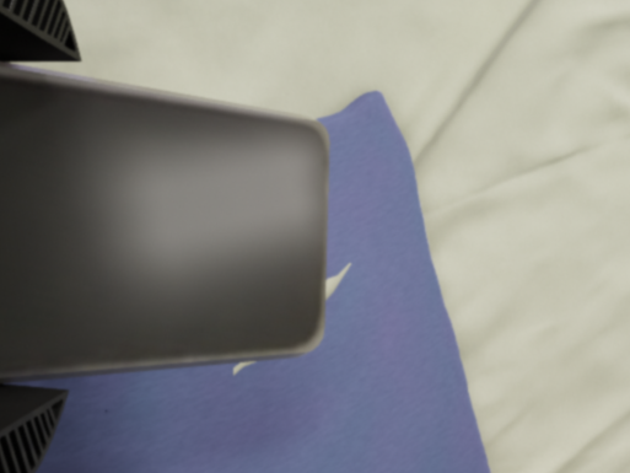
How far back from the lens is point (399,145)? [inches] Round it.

16 in

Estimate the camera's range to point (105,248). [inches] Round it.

7 in

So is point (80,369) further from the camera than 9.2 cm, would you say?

Yes

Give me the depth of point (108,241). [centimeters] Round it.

18 cm

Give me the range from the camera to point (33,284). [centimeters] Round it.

16 cm

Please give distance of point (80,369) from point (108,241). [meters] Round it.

0.04 m

